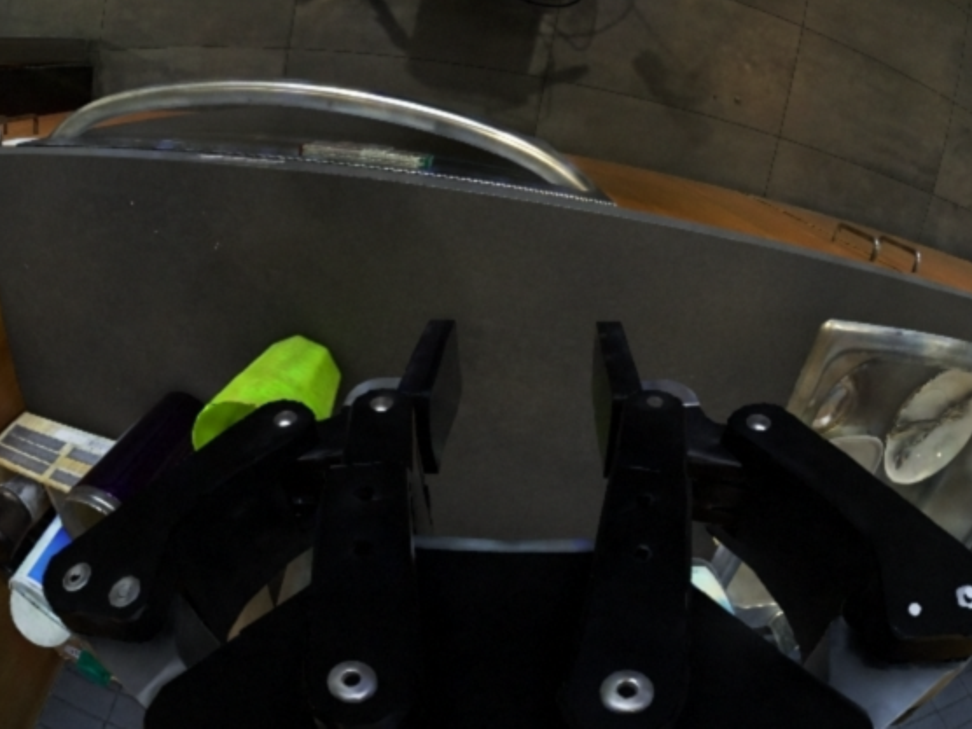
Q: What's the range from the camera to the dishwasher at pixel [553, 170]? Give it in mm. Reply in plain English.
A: Somewhere near 425 mm.
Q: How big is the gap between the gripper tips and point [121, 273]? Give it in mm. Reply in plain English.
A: It's 405 mm.
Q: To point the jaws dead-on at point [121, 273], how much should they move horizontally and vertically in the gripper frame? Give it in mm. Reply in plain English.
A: The in-plane displacement from the gripper axis to point [121, 273] amounts to 349 mm to the left and 40 mm down.
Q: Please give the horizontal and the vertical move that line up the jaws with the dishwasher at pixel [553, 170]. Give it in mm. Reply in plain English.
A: Move 11 mm to the right and 5 mm up to align with the dishwasher at pixel [553, 170].
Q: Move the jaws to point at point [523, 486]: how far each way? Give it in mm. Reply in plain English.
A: Shift it 15 mm to the left and 257 mm down.
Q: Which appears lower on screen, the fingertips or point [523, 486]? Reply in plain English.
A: Point [523, 486] is lower in the photo.
